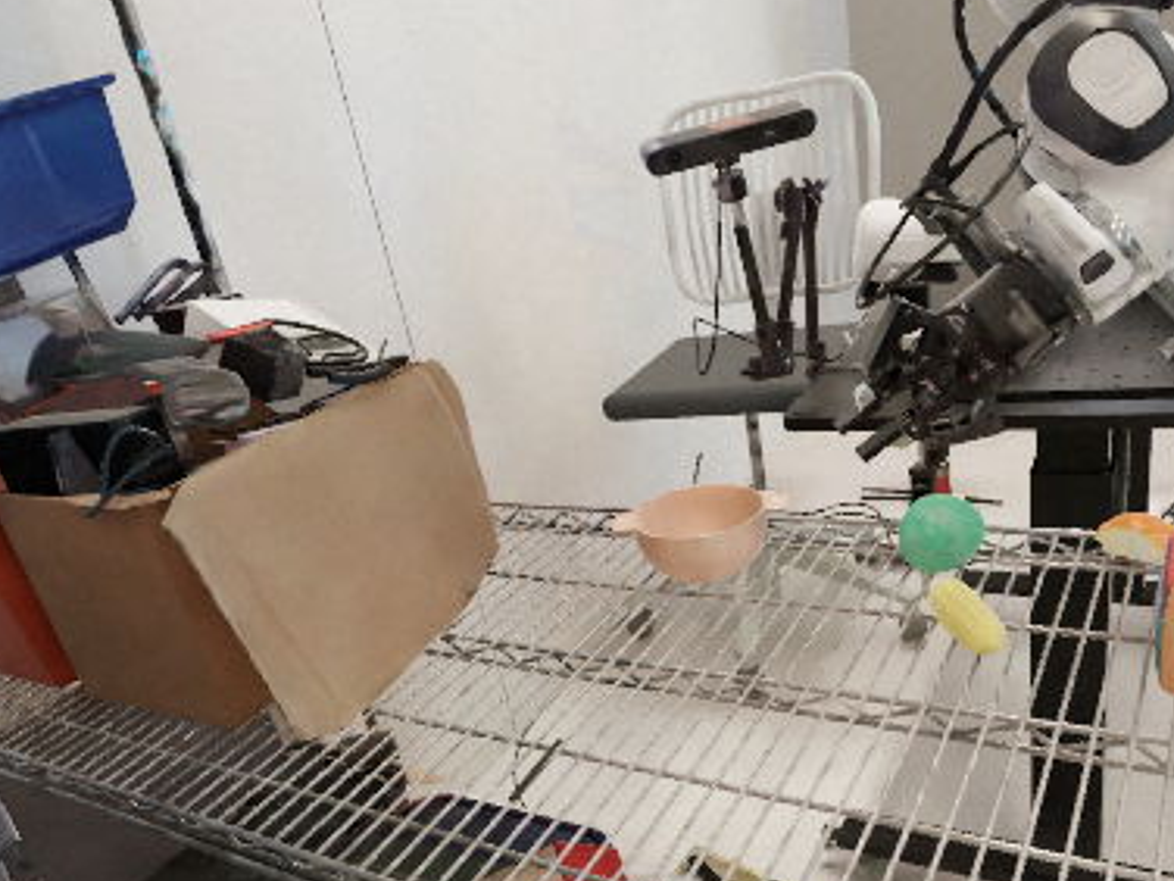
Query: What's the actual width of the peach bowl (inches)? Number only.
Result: 5.1
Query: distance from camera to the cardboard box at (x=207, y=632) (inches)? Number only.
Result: 30.2
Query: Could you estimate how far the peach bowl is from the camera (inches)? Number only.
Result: 36.2
